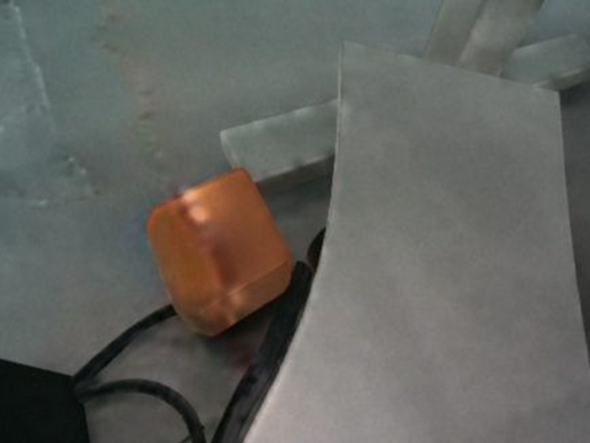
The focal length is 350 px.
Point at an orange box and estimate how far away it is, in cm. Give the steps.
Location: (200, 233)
Edges: (187, 190), (249, 314)
Apparent span = √((249 - 187)² + (314 - 190)²) = 139 px
Physical span ≈ 10.3 cm
Distance = focal length × physical span / apparent span = 350 × 10.3 / 139 = 25.9 cm
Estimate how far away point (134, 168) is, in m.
0.330
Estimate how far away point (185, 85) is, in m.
0.388
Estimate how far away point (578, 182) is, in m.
0.408
